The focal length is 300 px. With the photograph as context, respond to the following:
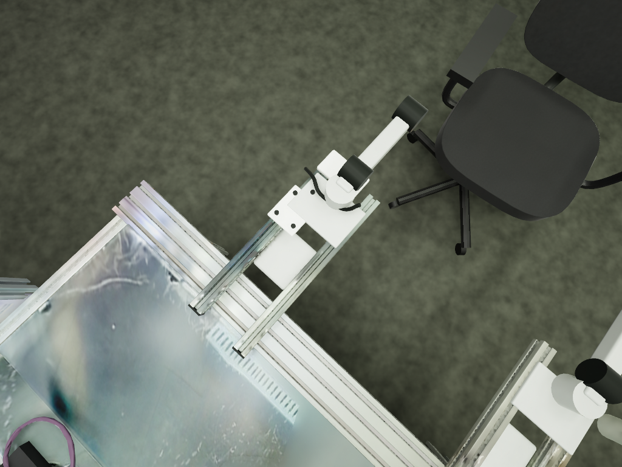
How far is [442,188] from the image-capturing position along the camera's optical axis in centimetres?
134.9

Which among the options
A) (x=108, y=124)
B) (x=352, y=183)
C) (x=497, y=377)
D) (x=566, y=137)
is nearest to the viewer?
(x=352, y=183)

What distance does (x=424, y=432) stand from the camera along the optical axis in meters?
1.26

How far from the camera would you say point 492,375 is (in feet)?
4.32

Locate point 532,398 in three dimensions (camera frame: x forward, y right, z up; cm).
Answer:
(54.9, 40.5, -30.2)

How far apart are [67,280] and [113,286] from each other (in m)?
0.09

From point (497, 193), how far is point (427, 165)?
1.862 feet

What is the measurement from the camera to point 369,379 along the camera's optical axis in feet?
4.25

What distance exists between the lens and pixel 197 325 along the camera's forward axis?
1.937 feet

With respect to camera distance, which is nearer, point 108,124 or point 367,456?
point 367,456

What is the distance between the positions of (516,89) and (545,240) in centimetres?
78.3

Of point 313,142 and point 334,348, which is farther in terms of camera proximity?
point 313,142

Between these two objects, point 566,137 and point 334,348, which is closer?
point 566,137

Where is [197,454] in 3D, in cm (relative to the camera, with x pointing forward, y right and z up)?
(54.8, -20.7, -40.3)

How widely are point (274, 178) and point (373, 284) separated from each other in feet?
2.25

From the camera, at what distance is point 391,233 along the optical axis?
142.1cm

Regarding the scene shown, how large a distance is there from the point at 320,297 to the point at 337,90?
1.05m

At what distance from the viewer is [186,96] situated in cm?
152.0

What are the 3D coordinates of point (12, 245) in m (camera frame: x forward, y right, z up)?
(1.352, -1.345, -0.056)

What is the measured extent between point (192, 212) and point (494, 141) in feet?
4.11

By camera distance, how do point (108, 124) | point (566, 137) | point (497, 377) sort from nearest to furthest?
point (566, 137), point (497, 377), point (108, 124)

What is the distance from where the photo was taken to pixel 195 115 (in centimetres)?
150.2

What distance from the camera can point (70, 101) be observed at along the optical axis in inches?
58.83
